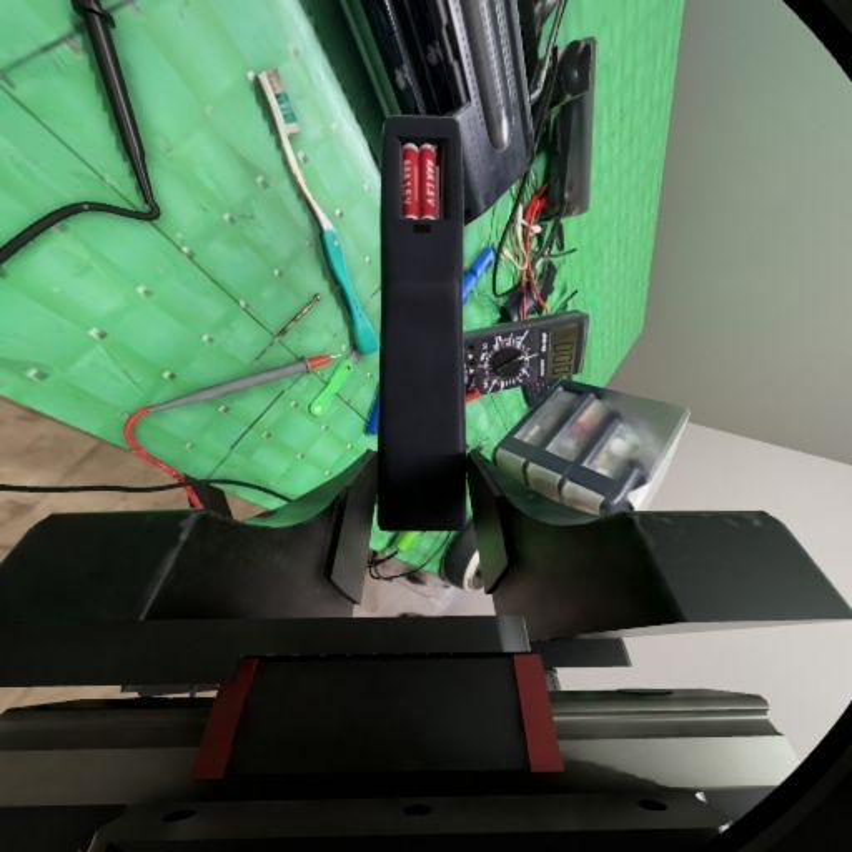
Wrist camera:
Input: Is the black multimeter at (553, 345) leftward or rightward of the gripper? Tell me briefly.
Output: Right, that's it.
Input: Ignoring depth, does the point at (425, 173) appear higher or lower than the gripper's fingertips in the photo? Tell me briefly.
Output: The point at (425, 173) is higher in the photo.
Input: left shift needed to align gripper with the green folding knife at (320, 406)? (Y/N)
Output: Y
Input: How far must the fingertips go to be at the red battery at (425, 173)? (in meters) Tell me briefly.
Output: Around 0.146 meters to the red battery at (425, 173).
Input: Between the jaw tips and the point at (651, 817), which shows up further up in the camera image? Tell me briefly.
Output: The jaw tips are further up in the camera image.
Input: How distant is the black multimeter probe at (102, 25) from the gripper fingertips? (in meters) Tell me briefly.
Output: 0.262 meters from the fingertips.
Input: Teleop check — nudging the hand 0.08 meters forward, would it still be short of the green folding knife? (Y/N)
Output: Y
